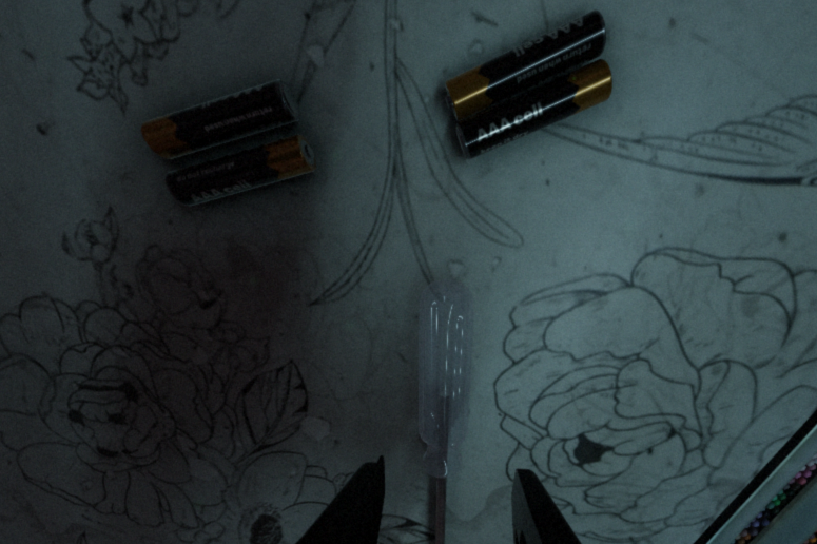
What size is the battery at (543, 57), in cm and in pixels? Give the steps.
Real span ≈ 4.4 cm
Edge pixels: (447, 103), (606, 28)
Span in the image = √((606 - 447)² + (103 - 28)²) = 176 px
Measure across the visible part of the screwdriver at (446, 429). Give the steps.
Real span ≈ 1.8 cm
Edge pixels: (418, 429), (467, 429)
Span in the image = 467 - 418 = 49 px
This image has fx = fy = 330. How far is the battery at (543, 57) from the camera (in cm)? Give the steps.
Distance = focal length × real span / span in the image = 330 × 4.4 / 176 = 8.3 cm
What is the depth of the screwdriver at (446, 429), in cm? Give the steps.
Distance = focal length × real span / span in the image = 330 × 1.8 / 49 = 12.1 cm
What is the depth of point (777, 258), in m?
0.114
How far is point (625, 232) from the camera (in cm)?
11.2
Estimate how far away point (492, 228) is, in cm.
11.3
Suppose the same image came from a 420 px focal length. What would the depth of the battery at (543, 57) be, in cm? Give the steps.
Distance = focal length × real span / span in the image = 420 × 4.4 / 176 = 10.5 cm
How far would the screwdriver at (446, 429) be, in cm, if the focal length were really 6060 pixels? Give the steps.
Distance = focal length × real span / span in the image = 6060 × 1.8 / 49 = 222.6 cm
